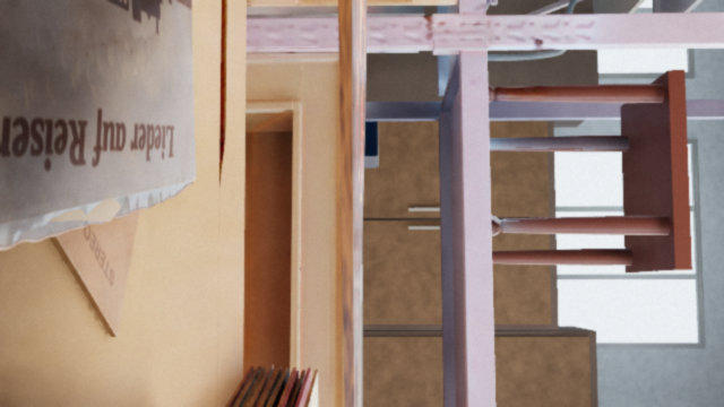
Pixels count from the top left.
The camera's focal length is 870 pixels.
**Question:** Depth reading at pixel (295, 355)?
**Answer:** around 1771mm

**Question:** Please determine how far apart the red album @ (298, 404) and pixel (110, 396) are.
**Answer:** around 265mm

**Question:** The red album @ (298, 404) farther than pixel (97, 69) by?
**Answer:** around 299mm

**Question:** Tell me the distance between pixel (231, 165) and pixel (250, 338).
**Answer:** around 1347mm

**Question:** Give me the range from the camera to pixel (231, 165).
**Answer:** around 686mm

